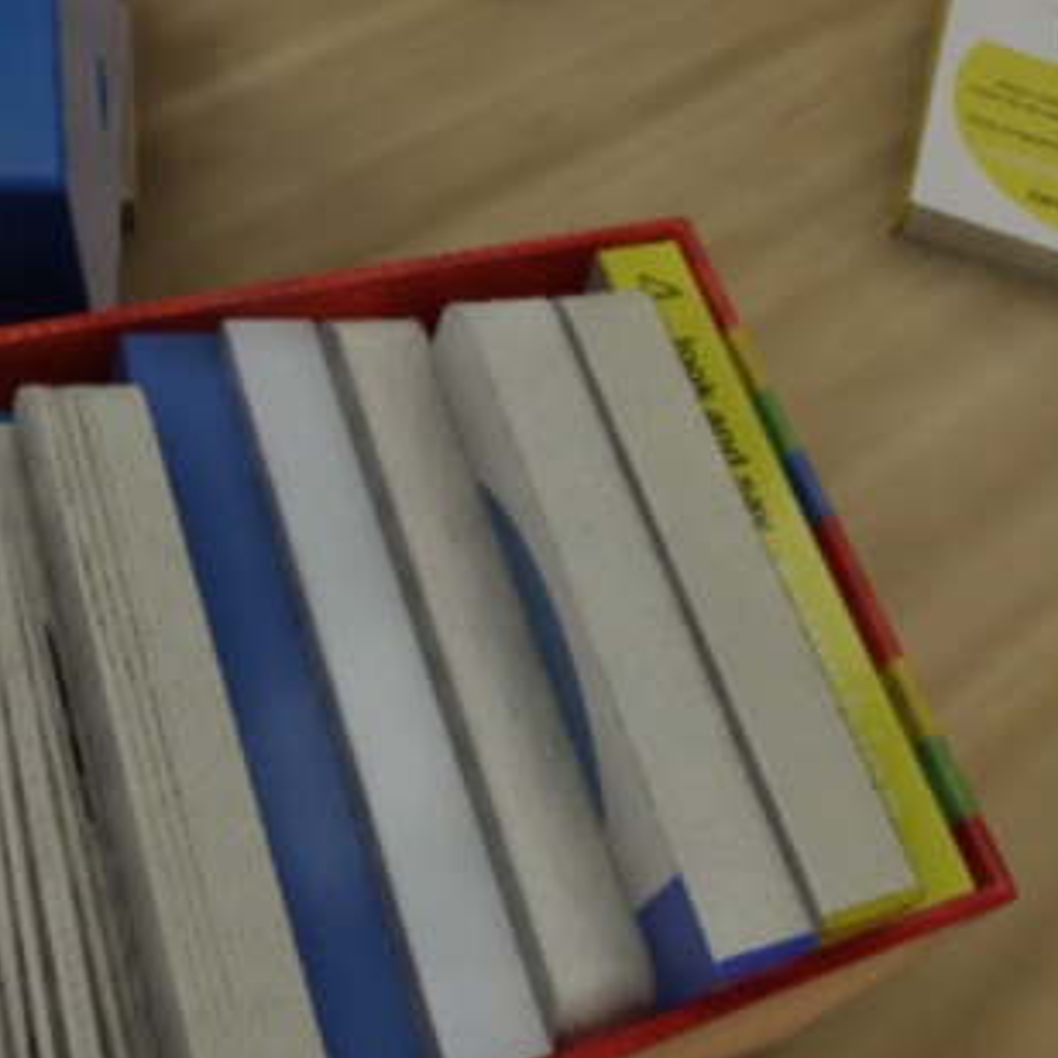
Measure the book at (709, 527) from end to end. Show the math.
Physical span ≈ 8.5 cm
Edge pixels: (613, 292), (872, 927)
Apparent span = √((872 - 613)² + (927 - 292)²) = 686 px
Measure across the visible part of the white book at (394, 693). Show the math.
Physical span ≈ 1.3 cm
Edge pixels: (326, 713), (432, 683)
Apparent span = √((432 - 326)² + (713 - 683)²) = 110 px
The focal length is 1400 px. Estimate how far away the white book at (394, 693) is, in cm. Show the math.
Distance = focal length · physical span / apparent span = 1400 · 1.3 / 110 = 16.5 cm
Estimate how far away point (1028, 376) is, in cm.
32.7
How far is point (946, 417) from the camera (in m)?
0.316
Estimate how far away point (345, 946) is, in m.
0.149
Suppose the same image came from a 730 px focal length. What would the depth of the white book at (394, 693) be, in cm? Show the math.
Distance = focal length · physical span / apparent span = 730 · 1.3 / 110 = 8.6 cm
